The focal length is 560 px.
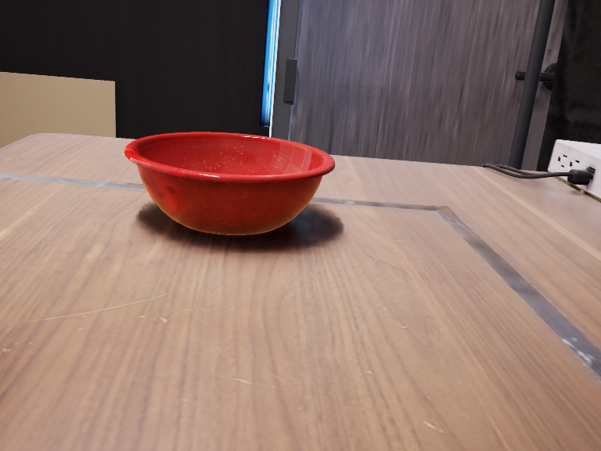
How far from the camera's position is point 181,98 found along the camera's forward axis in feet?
6.001

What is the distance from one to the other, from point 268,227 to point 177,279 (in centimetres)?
9.6

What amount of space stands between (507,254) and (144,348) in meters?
0.292

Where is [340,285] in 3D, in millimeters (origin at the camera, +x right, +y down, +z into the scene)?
(25, 38, 356)

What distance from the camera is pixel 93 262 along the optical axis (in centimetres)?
35.5

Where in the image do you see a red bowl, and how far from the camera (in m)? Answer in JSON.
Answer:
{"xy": [268, 177], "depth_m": 0.377}

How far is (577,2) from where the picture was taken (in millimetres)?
790

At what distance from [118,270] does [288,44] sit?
157.7 cm

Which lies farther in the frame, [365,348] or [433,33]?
[433,33]

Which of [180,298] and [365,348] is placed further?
[180,298]

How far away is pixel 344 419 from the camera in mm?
232

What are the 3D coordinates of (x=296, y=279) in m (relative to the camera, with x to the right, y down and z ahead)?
(-0.002, 0.035, 0.358)

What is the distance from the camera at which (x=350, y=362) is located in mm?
272

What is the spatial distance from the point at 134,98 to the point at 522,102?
1.286 m

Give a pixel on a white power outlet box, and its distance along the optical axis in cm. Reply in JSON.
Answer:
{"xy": [576, 156], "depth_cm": 67.6}

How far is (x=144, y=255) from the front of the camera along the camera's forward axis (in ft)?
1.223

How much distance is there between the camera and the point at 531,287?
1.244ft

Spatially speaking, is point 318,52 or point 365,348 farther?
point 318,52

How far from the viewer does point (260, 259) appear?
384mm
